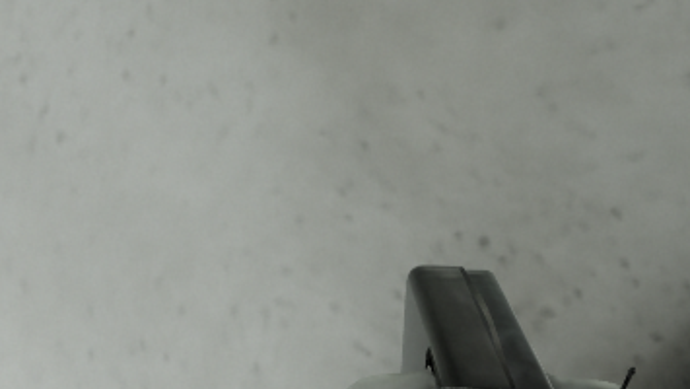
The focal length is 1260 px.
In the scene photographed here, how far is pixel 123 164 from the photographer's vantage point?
256mm

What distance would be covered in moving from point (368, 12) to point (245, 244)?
54 mm

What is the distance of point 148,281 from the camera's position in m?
0.254

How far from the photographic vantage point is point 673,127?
0.864ft

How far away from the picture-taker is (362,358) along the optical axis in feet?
0.838

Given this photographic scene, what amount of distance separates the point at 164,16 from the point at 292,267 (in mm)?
58

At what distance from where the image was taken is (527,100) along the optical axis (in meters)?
0.262

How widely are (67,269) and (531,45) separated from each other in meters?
0.106

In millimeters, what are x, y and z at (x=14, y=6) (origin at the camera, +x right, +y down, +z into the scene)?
(-69, -39, 258)

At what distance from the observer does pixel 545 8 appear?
0.867 ft

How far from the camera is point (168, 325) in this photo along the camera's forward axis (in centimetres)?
25.4

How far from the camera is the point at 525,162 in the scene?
10.28 inches

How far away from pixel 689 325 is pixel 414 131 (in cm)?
6.7

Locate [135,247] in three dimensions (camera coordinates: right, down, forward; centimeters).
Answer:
(-4.3, 1.1, 25.5)

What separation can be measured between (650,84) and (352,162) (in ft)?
0.207

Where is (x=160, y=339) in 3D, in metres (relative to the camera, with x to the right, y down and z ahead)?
(-0.038, 0.029, 0.254)

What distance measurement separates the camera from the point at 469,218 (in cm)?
25.9

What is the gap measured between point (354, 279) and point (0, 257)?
0.073 meters
